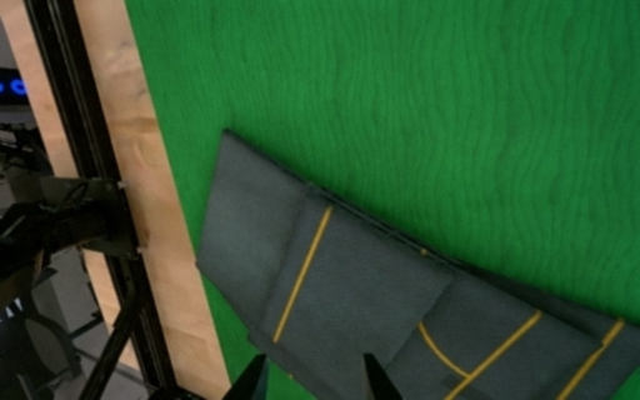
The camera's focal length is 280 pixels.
What's the range from the camera to the spot at x=553, y=125? Give it in centimetres. Tell me briefly. Somewhere near 12.2 centimetres.
Please give distance of the spot at x=273, y=310 from the spot at x=553, y=125. Give it in centimetres. Tell me briefly. Approximately 18.2 centimetres.
Would the spot at x=528, y=78 be farther from the viewpoint than the spot at x=120, y=204? Answer yes or no. No
i need the depth for the spot at x=376, y=181
Give it in centimetres. Answer in a sentence. It's about 16.2 centimetres away.
Okay, how far behind the spot at x=463, y=349 does the spot at x=293, y=329 sit? Give it in centimetres. Tell me briefly. Roughly 3.4 centimetres farther from the camera.
Along the viewing direction, how far away is the spot at x=273, y=310? Give it in centimetres. Answer in a sentence. The spot at x=273, y=310 sits about 18.7 centimetres away.
how far apart the spot at x=528, y=78 and the spot at x=120, y=204
Give it in centimetres. Tell me briefly. Just about 47.5 centimetres.
